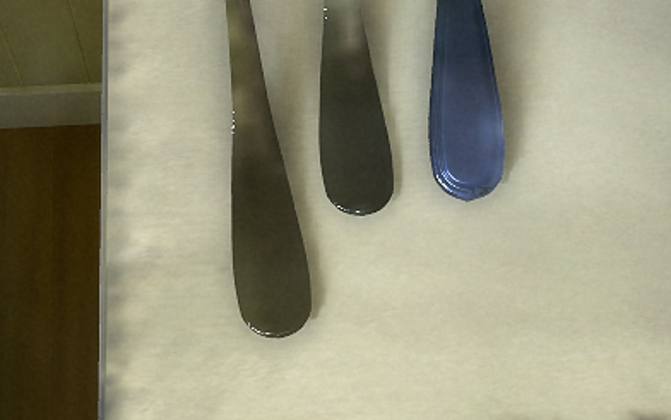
does the silver spoon at [452, 98] exceed 70 centimeters in distance from the camera
No
How far away from the viewer does the surface at [379, 198] sit in centimetres? Number only.
29.3
How far is the surface at [250, 69] from where the picture was taken in centimetres? Number only.
29.6
